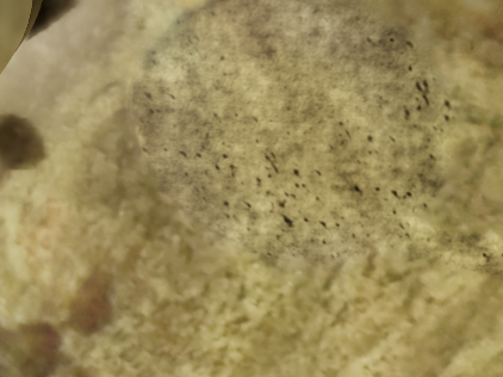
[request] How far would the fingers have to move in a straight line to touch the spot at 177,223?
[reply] Roughly 42.1 centimeters.
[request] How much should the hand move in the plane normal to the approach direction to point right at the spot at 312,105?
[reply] To line the gripper up with the spot at 312,105 in its own frame, it should move 0.9 centimeters to the left and 3.1 centimeters down.
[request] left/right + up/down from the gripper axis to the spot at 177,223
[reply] Move 9.3 centimeters to the left and 10.8 centimeters down.
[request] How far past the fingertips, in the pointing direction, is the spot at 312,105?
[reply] 37.3 centimeters from the fingertips.
